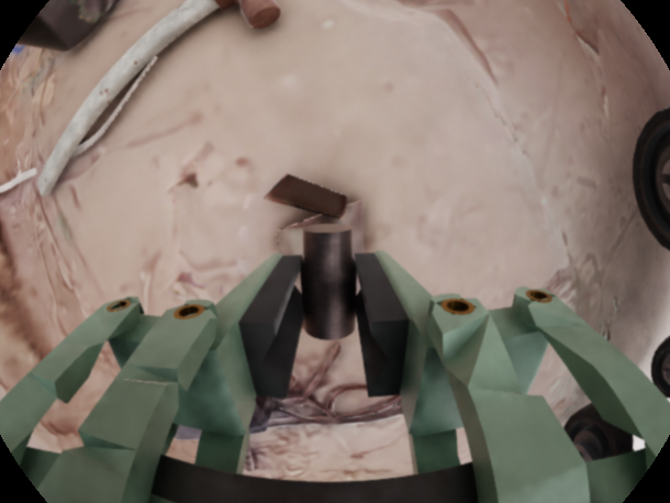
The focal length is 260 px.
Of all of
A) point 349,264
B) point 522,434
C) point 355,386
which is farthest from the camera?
point 355,386

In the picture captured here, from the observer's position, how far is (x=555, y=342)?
0.029m

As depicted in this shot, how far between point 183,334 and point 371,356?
0.146 feet

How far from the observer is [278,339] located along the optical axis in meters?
0.065

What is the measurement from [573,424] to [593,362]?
0.485 metres

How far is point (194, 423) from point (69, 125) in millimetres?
291

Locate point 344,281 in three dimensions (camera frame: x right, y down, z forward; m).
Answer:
(0.003, 0.010, 0.085)

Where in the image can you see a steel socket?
(319,298)

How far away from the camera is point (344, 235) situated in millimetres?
83

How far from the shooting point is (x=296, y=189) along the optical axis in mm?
148

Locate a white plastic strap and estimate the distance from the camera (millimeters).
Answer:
[77, 149], 159 millimeters

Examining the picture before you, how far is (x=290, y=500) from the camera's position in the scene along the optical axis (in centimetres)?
1.5

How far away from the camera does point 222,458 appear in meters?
0.038

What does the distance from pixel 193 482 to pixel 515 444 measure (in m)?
0.030

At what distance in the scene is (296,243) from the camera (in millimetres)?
180

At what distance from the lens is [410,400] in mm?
45

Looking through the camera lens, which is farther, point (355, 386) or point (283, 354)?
point (355, 386)

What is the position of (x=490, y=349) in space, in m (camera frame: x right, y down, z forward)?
(0.021, 0.013, 0.029)
